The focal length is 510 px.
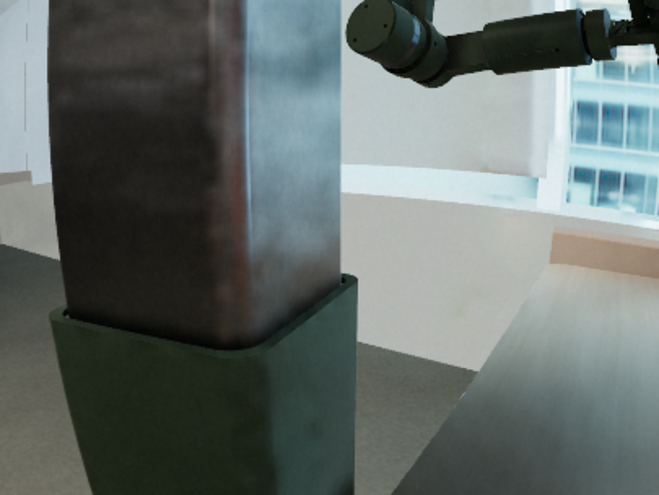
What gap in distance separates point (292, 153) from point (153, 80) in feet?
0.244

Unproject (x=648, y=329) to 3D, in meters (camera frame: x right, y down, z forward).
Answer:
(0.408, 0.096, 0.561)

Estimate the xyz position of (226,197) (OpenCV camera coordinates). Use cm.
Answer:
(-4.2, -2.1, 20.6)

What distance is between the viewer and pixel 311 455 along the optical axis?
272 millimetres

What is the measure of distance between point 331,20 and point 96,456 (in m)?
0.287

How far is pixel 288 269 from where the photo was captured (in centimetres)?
25.0

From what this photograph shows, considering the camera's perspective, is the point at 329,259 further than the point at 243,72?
Yes

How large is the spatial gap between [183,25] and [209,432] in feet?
0.591

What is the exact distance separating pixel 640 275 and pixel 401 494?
0.776 meters

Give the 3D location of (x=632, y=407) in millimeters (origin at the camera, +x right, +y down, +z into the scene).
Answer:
(268, 136, 381)

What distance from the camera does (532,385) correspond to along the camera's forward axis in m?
0.435

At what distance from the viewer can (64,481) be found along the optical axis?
1.307 m

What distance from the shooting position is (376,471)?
1423 millimetres

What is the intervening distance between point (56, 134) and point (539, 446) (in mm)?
376

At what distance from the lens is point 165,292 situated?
0.226 m

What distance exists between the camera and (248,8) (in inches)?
7.68

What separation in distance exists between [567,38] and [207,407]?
18.53 inches

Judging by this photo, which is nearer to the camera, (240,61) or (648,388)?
(240,61)

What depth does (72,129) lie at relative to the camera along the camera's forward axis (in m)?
0.230

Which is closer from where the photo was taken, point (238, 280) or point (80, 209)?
point (238, 280)

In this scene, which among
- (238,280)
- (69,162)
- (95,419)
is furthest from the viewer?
(95,419)

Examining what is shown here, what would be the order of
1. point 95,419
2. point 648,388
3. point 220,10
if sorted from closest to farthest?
point 220,10
point 95,419
point 648,388

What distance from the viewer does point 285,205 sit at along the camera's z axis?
0.793 feet
